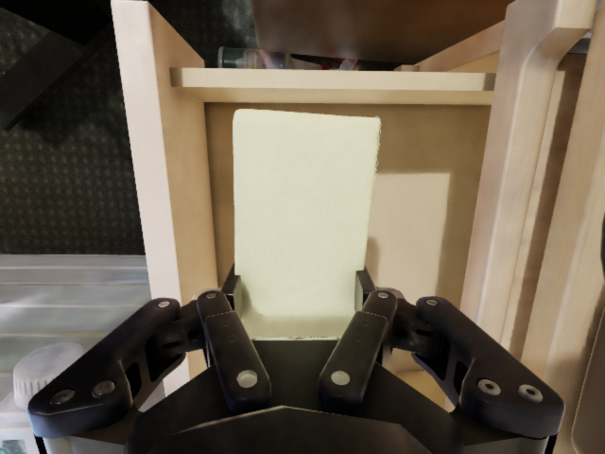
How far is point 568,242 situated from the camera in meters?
0.16

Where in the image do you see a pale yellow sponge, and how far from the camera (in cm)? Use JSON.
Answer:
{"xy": [283, 200], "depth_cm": 15.2}

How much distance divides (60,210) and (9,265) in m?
0.24

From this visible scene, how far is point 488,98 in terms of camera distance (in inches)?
10.48

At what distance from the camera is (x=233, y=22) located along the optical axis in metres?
0.75

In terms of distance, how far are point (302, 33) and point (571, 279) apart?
1.870ft

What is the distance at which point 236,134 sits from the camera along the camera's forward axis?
143mm

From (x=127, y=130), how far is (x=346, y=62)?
558 mm

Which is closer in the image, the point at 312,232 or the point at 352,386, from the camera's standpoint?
the point at 352,386

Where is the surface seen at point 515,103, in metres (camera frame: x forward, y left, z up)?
(0.172, -0.113, 0.066)

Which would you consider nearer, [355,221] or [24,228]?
[355,221]

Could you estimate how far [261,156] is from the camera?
14.6 centimetres

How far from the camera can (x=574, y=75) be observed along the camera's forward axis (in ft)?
0.57

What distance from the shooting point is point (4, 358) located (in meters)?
0.39

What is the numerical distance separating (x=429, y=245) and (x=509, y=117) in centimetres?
19.6

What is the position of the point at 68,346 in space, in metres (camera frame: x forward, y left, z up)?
(0.347, 0.252, -0.129)

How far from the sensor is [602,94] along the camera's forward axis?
14.4cm

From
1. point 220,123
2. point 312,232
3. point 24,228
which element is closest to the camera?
point 312,232
